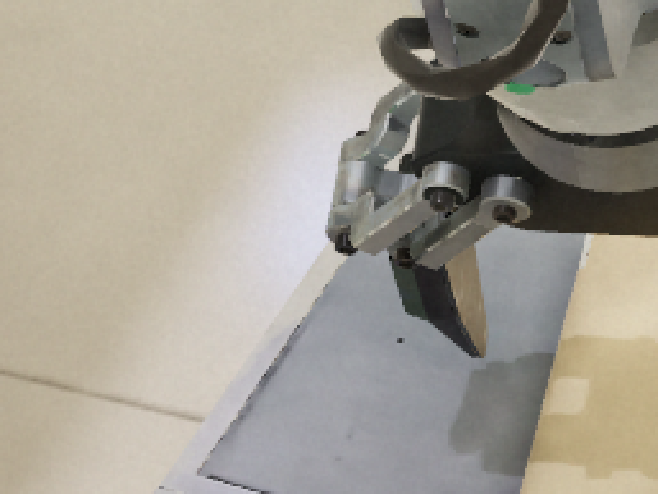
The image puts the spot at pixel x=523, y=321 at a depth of 4 ft.
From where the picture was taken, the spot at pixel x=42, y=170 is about 6 ft away.
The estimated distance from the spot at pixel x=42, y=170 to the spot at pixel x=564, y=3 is 3 ft.
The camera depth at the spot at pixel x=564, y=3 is 3 ft.
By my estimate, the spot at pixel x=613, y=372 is 4 ft from the camera.
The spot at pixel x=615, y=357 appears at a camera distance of 4 ft.
